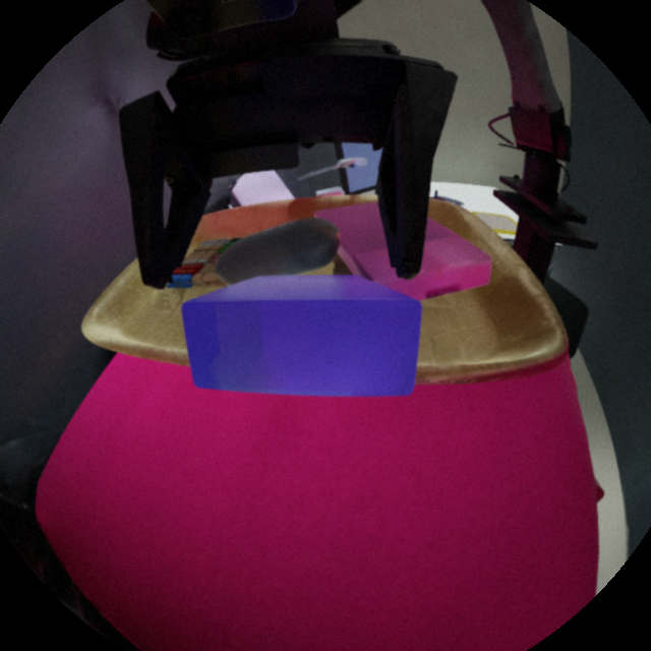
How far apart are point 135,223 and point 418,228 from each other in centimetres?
9.4

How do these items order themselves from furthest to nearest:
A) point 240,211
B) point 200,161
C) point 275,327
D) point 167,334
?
point 240,211 > point 167,334 > point 200,161 > point 275,327

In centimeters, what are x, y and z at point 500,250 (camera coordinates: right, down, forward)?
(12.3, -5.2, 15.1)

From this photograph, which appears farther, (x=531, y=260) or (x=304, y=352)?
(x=531, y=260)

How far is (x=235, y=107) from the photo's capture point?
0.083 meters

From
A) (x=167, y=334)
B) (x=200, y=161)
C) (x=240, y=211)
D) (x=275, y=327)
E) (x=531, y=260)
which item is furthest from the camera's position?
(x=531, y=260)

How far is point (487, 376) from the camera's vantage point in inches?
3.06

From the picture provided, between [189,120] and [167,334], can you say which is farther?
[167,334]

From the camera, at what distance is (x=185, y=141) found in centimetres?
8.9

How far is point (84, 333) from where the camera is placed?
11.8 cm

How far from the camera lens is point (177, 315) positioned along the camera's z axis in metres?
0.169

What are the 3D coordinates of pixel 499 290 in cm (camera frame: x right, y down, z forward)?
(10.9, -2.2, 13.9)

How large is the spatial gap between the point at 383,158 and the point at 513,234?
99.6 centimetres

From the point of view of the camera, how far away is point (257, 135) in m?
0.103

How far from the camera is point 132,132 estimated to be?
2.41 inches

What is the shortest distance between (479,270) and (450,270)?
25mm

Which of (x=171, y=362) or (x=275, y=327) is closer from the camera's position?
(x=275, y=327)

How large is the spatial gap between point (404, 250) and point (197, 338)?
0.063 meters

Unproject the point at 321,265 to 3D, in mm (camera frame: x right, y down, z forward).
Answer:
(-2, -37, 162)

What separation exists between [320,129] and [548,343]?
14.3cm

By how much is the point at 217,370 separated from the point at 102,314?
155 mm

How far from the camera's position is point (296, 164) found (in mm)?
122

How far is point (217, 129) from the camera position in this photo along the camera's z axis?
9.5 cm
